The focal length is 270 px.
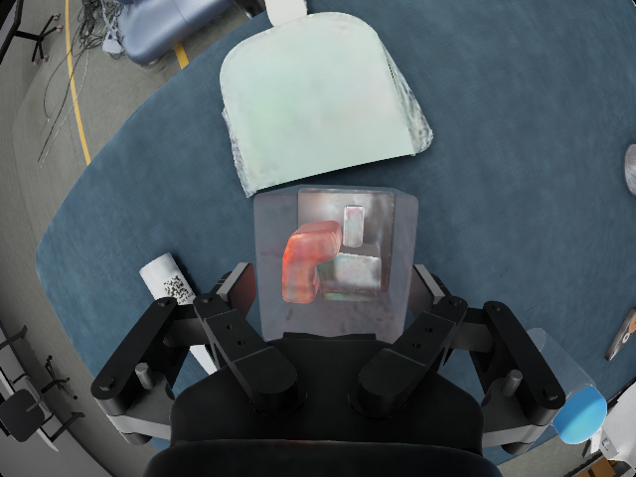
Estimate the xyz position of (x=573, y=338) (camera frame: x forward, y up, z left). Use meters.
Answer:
(0.211, -0.122, -0.313)

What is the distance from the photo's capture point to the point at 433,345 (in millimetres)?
69

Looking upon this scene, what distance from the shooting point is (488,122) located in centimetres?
18.5

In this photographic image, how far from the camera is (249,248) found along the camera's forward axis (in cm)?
24.3

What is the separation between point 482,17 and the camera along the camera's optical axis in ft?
0.519

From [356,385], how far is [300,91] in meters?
0.185

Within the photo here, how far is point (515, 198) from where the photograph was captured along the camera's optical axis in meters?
0.195

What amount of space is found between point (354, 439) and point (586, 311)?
35.0 centimetres

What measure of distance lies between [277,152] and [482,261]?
0.199 meters

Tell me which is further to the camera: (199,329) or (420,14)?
(420,14)

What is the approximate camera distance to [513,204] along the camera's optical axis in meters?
0.197

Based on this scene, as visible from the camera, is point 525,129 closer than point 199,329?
No

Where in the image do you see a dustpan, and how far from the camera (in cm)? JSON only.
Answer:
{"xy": [323, 117], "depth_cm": 18.5}

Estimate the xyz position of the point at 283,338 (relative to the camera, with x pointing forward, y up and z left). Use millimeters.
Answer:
(85, -33, 11)

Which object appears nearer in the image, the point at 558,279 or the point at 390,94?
the point at 390,94

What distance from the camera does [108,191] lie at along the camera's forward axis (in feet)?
0.844

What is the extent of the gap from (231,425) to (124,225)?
11.88 inches

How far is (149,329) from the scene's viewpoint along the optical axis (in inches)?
3.19
